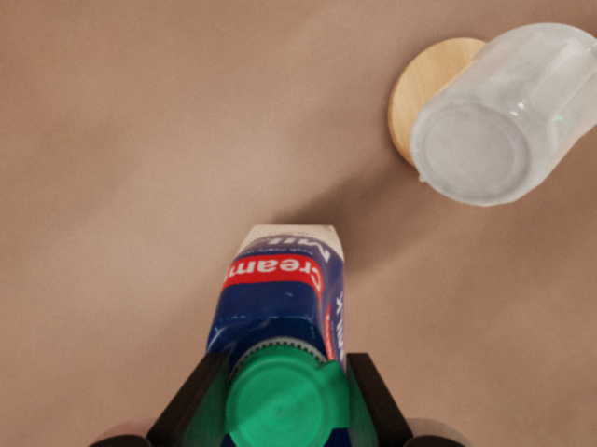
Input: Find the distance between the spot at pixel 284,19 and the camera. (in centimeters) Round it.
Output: That's 27 cm.
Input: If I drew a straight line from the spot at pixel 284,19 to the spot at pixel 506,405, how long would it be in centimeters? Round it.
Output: It comes to 49 cm.
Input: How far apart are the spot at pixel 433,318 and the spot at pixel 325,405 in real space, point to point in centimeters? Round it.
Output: Approximately 29 cm.
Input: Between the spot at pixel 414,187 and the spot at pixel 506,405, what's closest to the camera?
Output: That's the spot at pixel 414,187.
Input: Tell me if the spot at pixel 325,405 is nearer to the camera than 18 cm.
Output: Yes.
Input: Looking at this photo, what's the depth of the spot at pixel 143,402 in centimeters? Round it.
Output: 34 cm from the camera.
